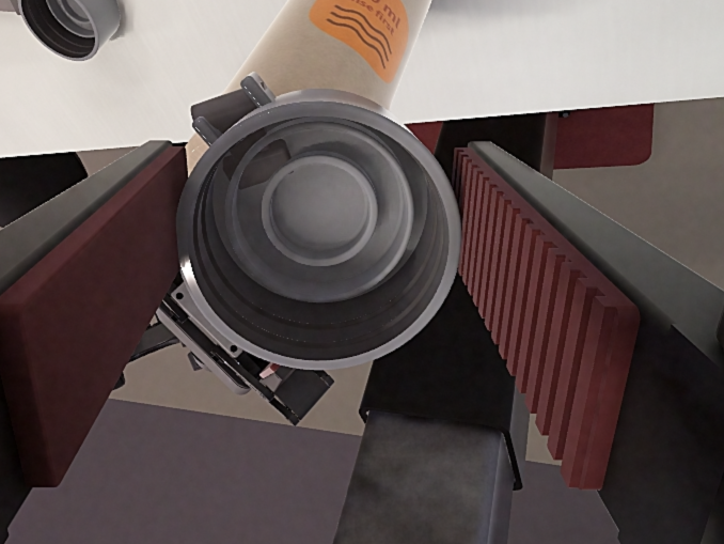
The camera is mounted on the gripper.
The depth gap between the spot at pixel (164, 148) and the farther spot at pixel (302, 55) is eight centimetres.
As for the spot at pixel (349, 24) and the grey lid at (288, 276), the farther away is the spot at pixel (349, 24).
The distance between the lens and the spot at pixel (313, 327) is thirteen centimetres.
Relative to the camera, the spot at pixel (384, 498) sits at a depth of fifty-eight centimetres.
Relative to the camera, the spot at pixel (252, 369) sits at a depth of thirty-five centimetres.
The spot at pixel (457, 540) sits fifty-four centimetres from the camera.
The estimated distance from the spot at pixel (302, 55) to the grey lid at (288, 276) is nine centimetres.
